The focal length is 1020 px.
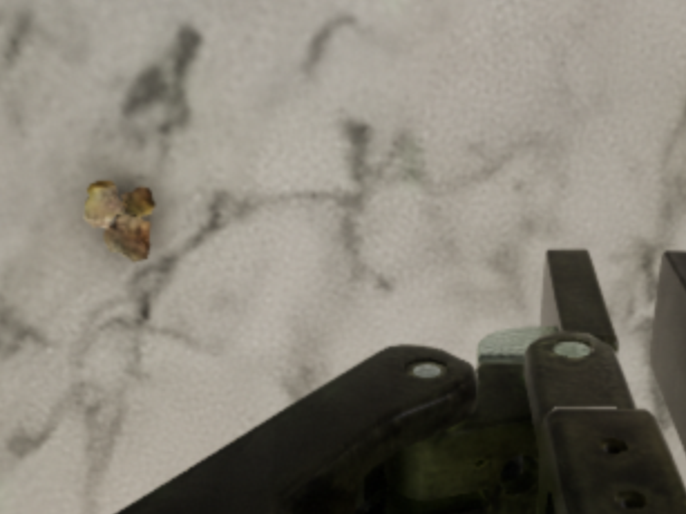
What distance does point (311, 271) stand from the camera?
27.2cm

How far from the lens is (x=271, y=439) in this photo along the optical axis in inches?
4.22

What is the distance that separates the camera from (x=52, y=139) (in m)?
0.265

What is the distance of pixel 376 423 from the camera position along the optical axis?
0.110 metres

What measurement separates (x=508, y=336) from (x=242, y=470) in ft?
0.169

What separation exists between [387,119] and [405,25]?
0.023m

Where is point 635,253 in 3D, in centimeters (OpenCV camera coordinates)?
(7.8, -0.1, 26.5)

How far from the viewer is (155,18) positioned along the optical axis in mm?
254

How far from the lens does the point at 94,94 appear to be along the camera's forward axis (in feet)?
0.855

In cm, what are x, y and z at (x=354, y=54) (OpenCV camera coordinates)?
(0.4, -4.8, 25.3)

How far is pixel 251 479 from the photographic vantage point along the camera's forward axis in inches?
3.94

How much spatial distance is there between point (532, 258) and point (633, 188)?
0.032 metres

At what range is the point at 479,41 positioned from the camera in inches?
9.84

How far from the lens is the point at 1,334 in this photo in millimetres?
283

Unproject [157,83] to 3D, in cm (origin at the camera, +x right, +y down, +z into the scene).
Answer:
(-4.3, -4.1, 25.9)

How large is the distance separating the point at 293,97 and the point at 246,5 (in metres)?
0.023
